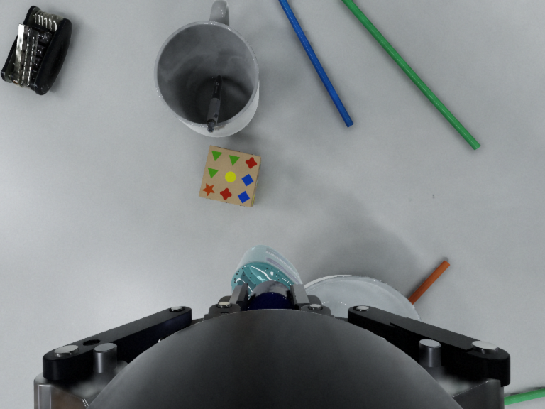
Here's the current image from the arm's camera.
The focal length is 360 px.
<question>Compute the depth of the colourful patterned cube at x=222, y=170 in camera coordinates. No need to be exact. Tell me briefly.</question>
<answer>36 cm or so.</answer>
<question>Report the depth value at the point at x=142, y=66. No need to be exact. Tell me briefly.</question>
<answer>Somewhere near 41 cm.</answer>
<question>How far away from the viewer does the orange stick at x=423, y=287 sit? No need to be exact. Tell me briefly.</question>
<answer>Its depth is about 41 cm.</answer>
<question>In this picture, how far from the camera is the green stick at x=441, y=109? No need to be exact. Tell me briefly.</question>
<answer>41 cm.</answer>
